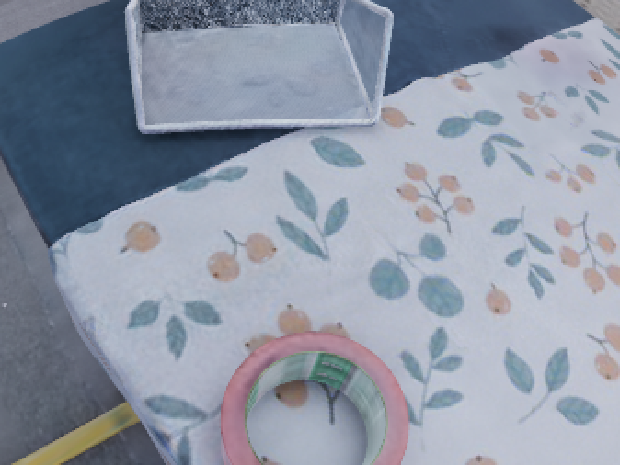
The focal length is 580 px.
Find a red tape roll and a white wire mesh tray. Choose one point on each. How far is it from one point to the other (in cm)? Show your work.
Red tape roll: pixel (374, 379), depth ~ 31.8 cm
White wire mesh tray: pixel (190, 85), depth ~ 47.5 cm
Difference in the image plane ~ 26.1 cm
Depth difference = 47.5 - 31.8 = 15.7 cm
Distance = sqrt(difference in the image plane**2 + depth difference**2) = sqrt(26.1**2 + 15.7**2) = 30.5 cm
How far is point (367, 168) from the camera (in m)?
0.462
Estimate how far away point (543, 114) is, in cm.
54.7
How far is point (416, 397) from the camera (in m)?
0.364
